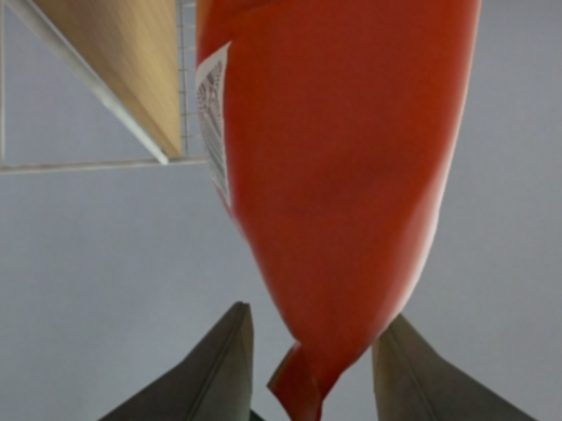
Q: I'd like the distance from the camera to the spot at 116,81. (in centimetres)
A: 26 centimetres.
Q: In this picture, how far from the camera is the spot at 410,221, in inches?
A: 4 inches.
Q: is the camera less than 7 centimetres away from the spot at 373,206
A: No.
